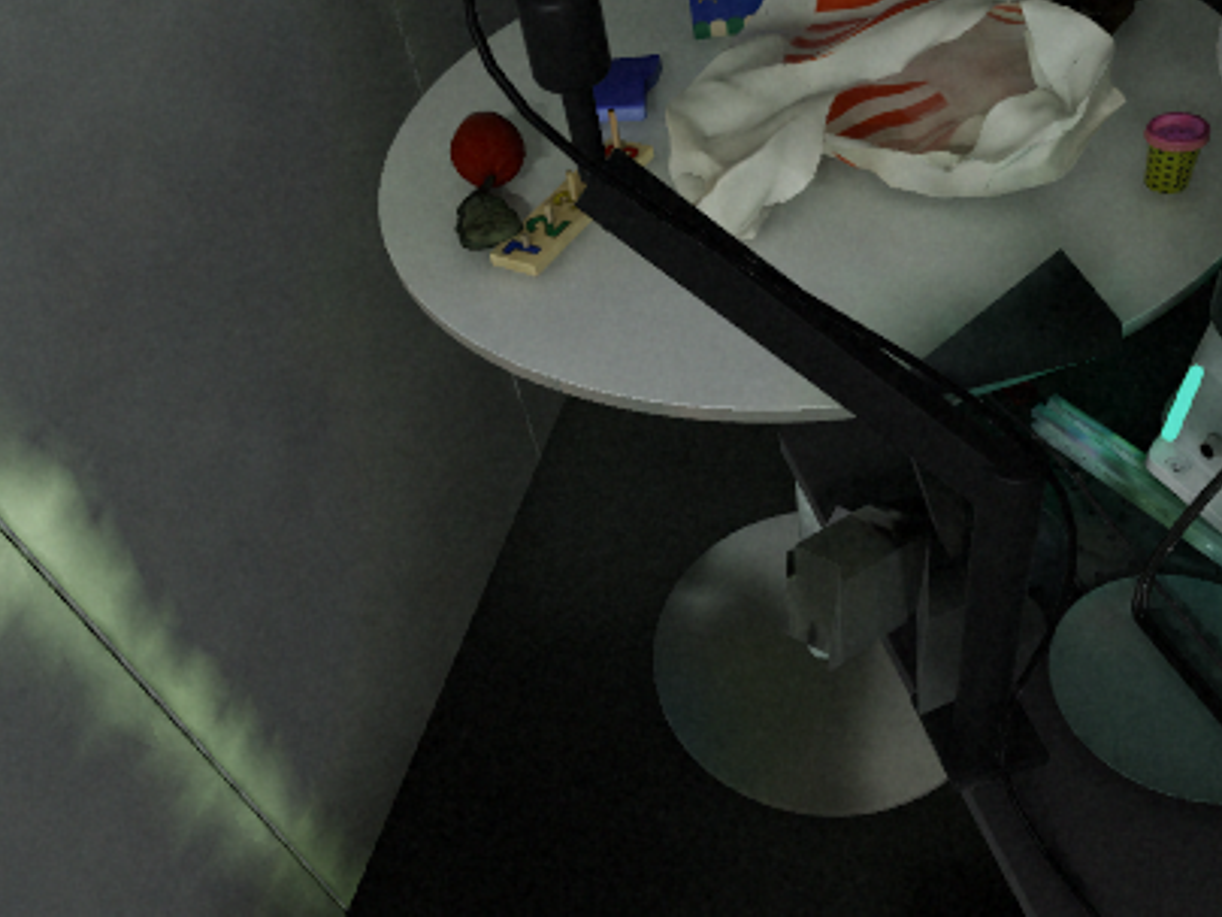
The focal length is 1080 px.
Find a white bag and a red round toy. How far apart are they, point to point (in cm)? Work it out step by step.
White bag: pixel (975, 55), depth ≈ 116.1 cm
Red round toy: pixel (488, 149), depth ≈ 108.6 cm
Difference in the image plane ≈ 52.6 cm
Depth difference = 116.1 - 108.6 = 7.5 cm
Straight-line distance = sqrt(difference in the image plane^2 + depth difference^2) = sqrt(52.6^2 + 7.5^2) = 53.1 cm
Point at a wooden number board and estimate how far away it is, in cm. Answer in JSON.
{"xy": [536, 249], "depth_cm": 102.3}
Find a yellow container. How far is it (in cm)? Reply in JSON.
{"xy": [1169, 174], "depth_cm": 93.7}
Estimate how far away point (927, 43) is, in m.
0.968
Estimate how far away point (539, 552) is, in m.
2.175
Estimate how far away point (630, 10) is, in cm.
137.9
